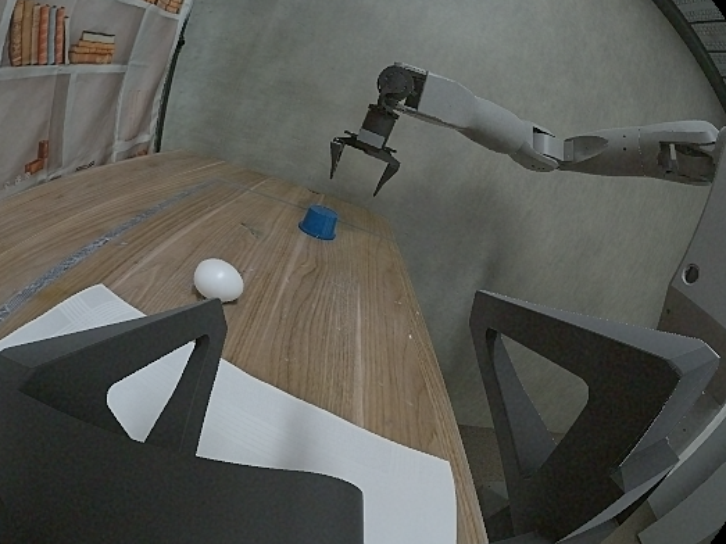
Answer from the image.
camera to point (129, 279) distance pls
A rough figure will do.
Answer:
11 in
Using depth, how far is the white egg seen at (206, 278) from point (332, 83)? A rough figure will do.
Answer:
30 in
I want to know how far point (154, 190) is from point (129, 279). A rough figure will do.
Answer:
12 in
Looking at this photo, what's the depth of the white egg seen at (206, 278)? A rough figure will do.
Answer:
11 in
For point (332, 83) and point (165, 468), how much farther from the camera is the first? A rough figure will do.
Answer:
30 in
depth from camera for point (131, 265)
A rough figure will do.
Answer:
12 in
